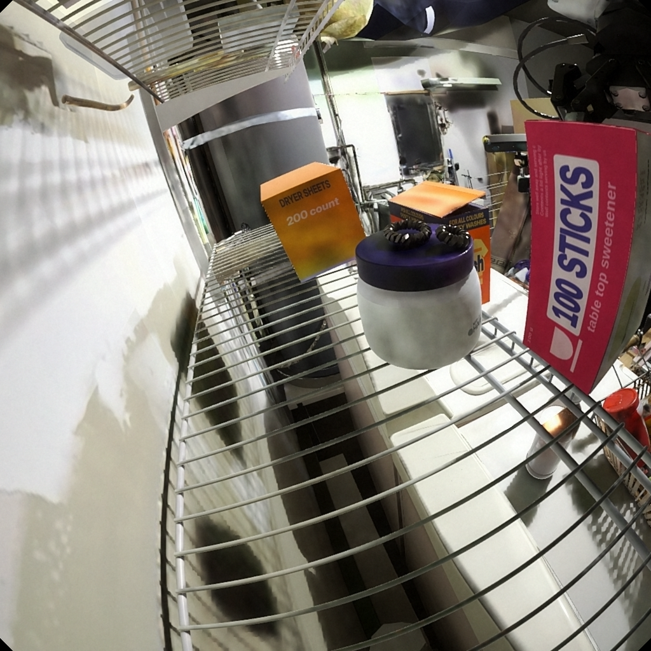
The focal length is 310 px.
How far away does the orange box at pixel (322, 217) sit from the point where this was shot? 36.6 cm
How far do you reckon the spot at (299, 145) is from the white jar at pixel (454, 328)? 98.4 cm
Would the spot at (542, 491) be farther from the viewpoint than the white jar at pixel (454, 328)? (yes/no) yes
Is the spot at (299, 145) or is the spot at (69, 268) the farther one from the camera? the spot at (299, 145)
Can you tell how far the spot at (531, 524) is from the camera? 32.1 cm
